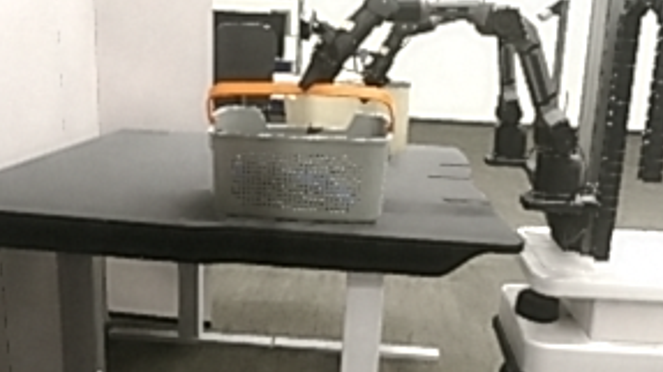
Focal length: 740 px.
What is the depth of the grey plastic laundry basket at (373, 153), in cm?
144.7
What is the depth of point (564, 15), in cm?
180.0
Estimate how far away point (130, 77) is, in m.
2.59
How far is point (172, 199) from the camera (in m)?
1.60
